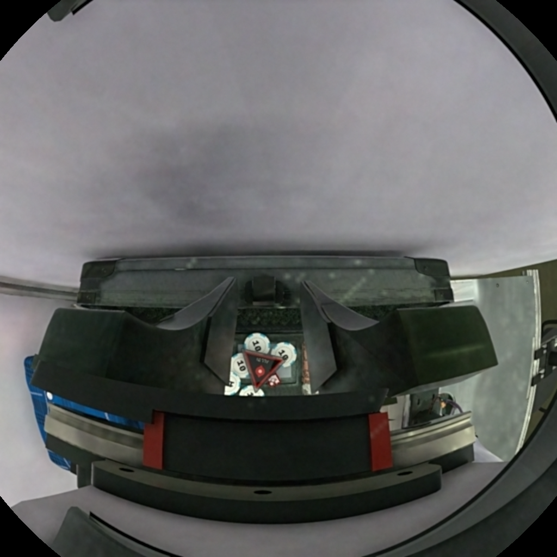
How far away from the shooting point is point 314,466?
23mm

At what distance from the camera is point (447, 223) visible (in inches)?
5.25

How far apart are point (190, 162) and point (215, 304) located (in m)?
0.056

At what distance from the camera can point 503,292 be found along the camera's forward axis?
447mm

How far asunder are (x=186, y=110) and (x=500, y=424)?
887 mm

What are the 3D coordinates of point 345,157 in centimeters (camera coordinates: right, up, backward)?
(2.3, 4.1, -7.3)

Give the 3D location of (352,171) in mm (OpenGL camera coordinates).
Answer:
(28, 40, -82)

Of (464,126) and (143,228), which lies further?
(143,228)

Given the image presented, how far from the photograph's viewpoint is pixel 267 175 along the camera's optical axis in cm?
8.5

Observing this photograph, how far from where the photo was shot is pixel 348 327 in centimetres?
6.7

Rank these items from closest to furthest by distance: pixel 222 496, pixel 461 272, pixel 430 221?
pixel 222 496
pixel 430 221
pixel 461 272

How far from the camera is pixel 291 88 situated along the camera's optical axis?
0.145 feet

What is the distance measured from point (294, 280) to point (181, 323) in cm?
10.4

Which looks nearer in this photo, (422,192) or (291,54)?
(291,54)

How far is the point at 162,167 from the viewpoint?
72 mm

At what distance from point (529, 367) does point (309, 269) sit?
85.0 cm

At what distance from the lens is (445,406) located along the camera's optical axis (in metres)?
0.412
